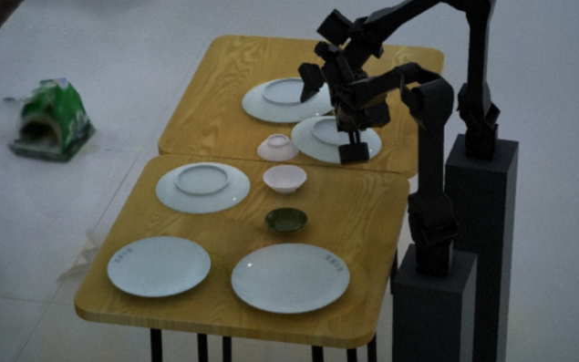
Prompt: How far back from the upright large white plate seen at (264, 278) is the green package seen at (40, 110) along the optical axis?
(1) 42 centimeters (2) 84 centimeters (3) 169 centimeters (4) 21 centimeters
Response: 3

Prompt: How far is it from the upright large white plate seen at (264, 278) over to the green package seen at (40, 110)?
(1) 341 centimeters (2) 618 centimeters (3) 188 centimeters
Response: 3

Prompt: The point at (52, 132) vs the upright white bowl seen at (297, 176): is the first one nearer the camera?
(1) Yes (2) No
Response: 2

